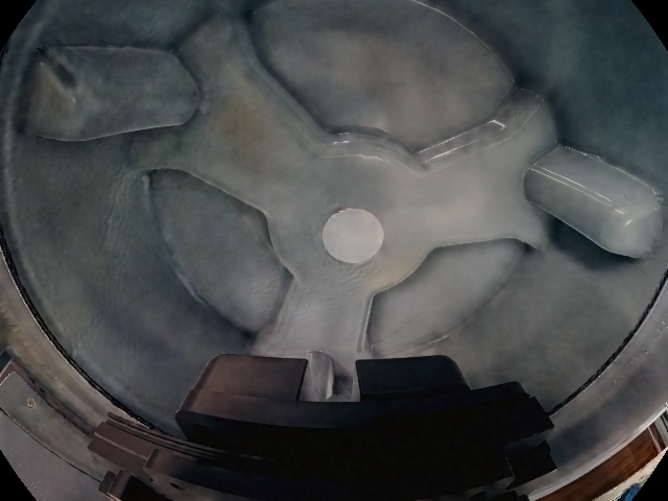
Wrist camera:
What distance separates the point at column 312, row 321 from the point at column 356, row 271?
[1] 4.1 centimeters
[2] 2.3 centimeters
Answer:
1
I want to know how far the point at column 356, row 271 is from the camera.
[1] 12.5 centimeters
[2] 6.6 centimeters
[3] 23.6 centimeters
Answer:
1
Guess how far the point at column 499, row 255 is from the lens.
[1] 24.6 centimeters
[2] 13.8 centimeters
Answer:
2
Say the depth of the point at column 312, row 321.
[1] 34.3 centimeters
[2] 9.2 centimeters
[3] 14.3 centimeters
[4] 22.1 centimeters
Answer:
3
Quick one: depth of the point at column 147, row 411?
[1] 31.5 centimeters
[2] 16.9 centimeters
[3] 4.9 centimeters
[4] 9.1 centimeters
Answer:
4
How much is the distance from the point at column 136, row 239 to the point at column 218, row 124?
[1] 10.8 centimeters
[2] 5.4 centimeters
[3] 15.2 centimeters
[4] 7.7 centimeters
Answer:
4
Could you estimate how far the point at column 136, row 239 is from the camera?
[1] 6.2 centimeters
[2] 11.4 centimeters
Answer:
2
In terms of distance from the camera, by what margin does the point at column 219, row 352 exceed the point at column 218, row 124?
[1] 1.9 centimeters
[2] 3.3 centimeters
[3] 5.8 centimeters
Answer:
3
